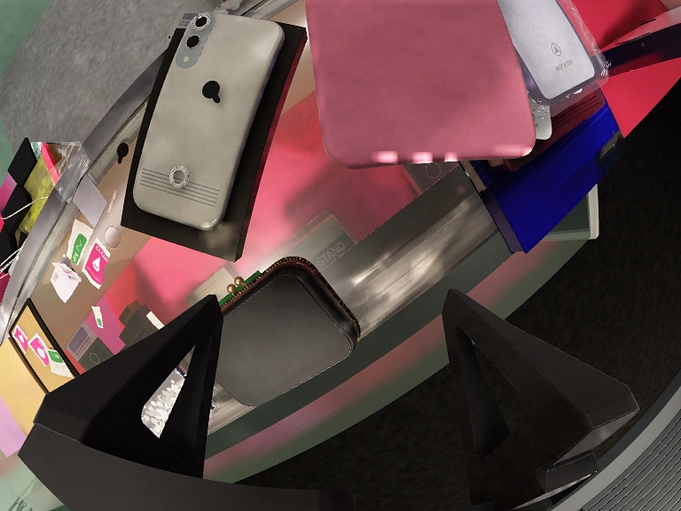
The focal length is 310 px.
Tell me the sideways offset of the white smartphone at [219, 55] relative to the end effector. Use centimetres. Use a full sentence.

Taken left-right from the claw, the white smartphone at [219, 55] is located 7.3 centimetres to the left.

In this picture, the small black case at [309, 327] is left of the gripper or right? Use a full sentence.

With respect to the fingers, the small black case at [309, 327] is located on the left.

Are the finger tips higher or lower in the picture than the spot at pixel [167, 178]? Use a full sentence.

In the picture, the finger tips appear lower than the spot at pixel [167, 178].

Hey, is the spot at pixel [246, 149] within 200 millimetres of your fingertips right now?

yes

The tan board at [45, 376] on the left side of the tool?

yes

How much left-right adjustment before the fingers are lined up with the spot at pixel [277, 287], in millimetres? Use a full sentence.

Measured left/right from the fingertips, the spot at pixel [277, 287] sits 34 millimetres to the left.

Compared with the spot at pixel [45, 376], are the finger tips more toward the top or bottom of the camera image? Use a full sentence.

The finger tips are nearer the top of the camera image than the spot at pixel [45, 376].

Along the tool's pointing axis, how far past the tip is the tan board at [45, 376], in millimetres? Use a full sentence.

Along the gripper's pointing direction, the tan board at [45, 376] lies ahead of the fingertips by 35 millimetres.

